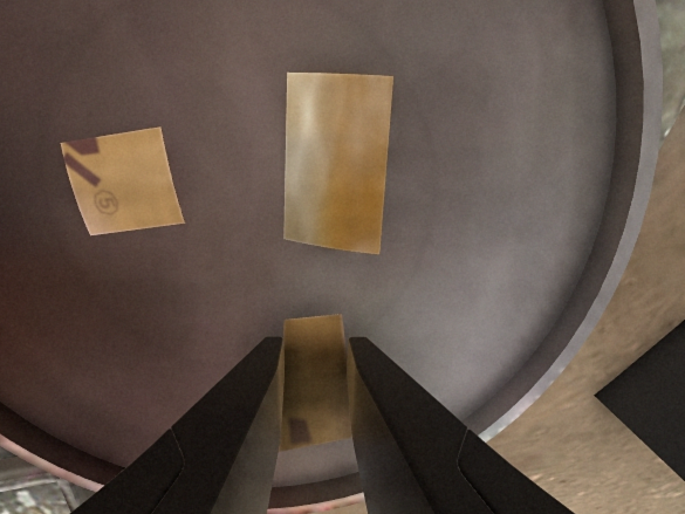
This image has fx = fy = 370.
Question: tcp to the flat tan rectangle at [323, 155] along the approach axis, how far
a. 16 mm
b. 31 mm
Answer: b

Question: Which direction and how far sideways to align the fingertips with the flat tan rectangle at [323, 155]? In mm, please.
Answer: Right: 4 mm.

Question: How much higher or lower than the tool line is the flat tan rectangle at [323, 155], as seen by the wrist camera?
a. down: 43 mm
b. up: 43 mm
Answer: b

